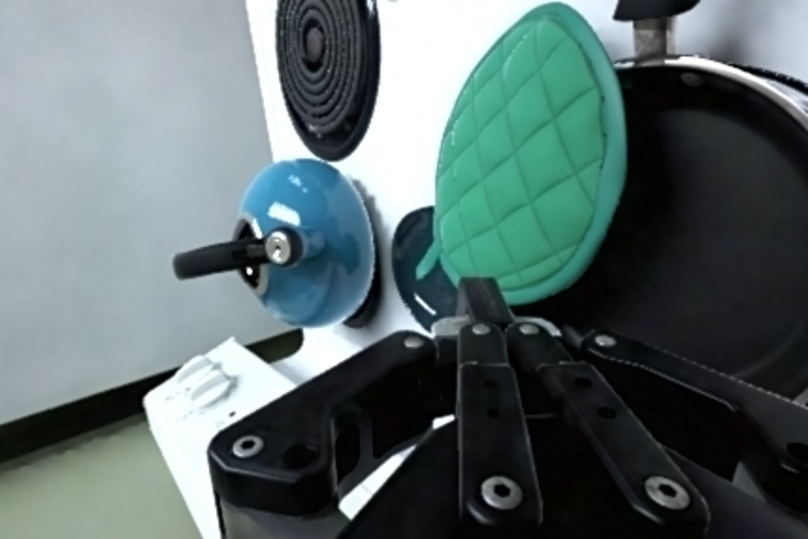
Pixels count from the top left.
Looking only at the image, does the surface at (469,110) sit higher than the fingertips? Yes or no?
Yes.
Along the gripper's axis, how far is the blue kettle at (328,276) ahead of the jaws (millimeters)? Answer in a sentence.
The approach depth from the fingertips to the blue kettle at (328,276) is about 301 mm.
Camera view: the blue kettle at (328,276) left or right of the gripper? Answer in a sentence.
Horizontally, the blue kettle at (328,276) is offset from the gripper to the left.
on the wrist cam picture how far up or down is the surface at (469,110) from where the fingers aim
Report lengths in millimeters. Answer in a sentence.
In the tool frame, the up-or-down offset from the tool line to the surface at (469,110) is 51 mm up.
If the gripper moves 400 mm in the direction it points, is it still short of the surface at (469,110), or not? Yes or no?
No
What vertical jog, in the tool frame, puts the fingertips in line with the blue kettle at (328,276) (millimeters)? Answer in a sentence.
The TCP, moving up or down in the end effector's frame to center on the blue kettle at (328,276), needs to go 115 mm down.
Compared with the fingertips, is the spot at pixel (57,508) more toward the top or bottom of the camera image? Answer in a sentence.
The spot at pixel (57,508) is closer to the bottom edge than the fingertips.
